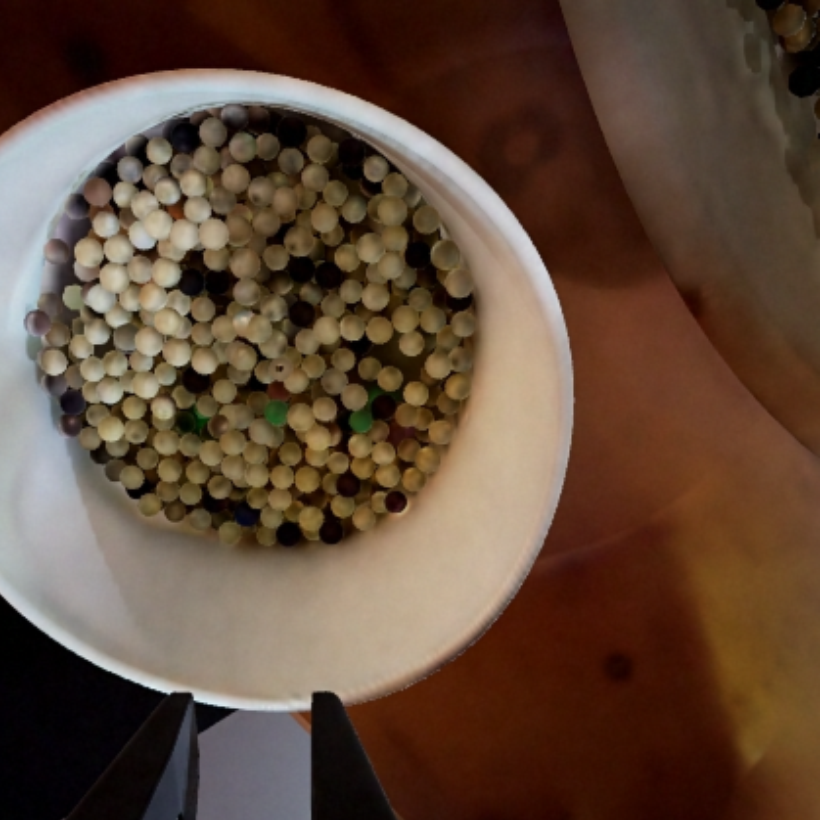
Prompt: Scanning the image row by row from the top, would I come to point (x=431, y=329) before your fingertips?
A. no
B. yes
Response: B. yes

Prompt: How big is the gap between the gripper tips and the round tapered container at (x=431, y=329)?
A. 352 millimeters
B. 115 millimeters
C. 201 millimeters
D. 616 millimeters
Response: B. 115 millimeters

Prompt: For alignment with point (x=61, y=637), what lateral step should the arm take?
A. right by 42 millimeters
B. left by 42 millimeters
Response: B. left by 42 millimeters

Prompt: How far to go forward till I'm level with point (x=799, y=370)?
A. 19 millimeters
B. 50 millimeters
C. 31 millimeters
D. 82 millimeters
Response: D. 82 millimeters

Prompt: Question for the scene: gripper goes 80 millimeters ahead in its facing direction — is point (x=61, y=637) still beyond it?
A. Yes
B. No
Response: B. No

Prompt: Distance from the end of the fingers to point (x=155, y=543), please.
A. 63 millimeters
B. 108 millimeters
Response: B. 108 millimeters

